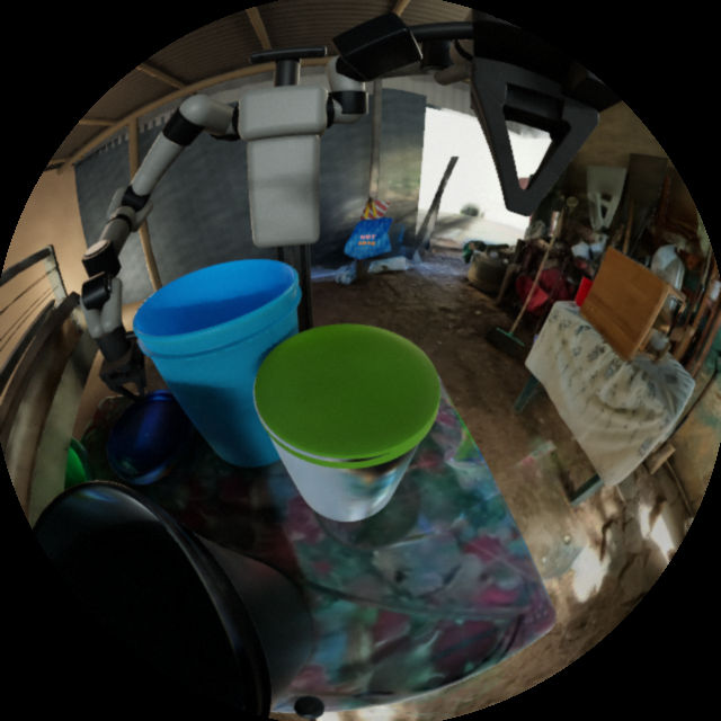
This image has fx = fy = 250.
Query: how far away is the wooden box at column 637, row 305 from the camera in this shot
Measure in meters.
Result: About 0.55 m.
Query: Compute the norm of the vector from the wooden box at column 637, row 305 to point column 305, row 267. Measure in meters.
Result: About 1.26 m.
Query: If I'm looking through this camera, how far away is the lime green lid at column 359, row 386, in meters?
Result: About 0.17 m.
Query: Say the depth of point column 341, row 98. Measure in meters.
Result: About 0.35 m.
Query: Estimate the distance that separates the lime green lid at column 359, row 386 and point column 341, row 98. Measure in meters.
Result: About 0.62 m.
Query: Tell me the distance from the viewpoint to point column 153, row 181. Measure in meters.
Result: About 0.34 m.
